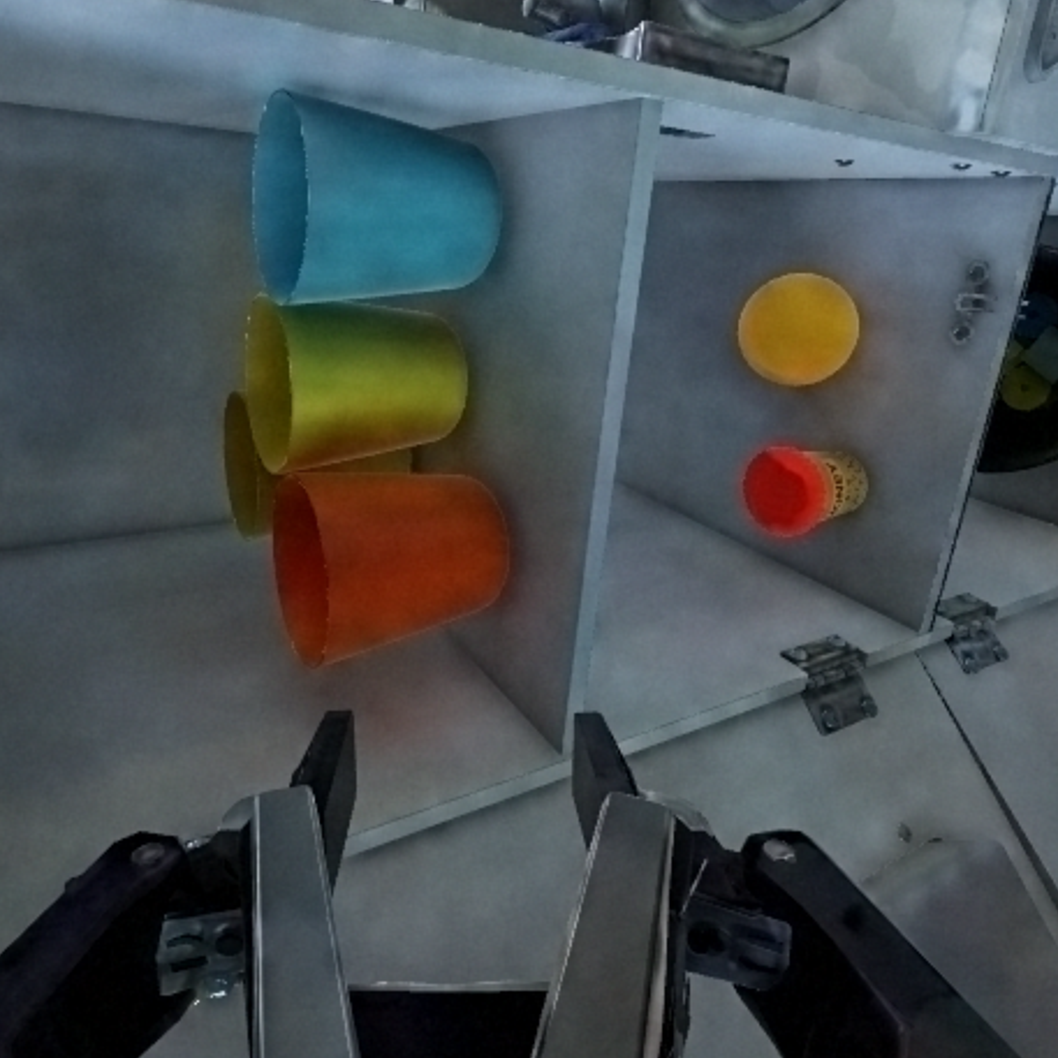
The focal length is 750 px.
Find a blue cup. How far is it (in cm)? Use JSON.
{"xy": [373, 184], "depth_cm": 25.7}
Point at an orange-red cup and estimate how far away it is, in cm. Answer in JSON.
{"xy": [346, 533], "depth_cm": 26.7}
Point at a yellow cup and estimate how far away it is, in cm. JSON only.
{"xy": [348, 390], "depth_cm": 29.3}
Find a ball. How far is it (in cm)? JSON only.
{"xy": [825, 332], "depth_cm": 39.6}
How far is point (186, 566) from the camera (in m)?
0.42
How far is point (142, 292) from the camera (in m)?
0.42
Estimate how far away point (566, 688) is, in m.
0.29
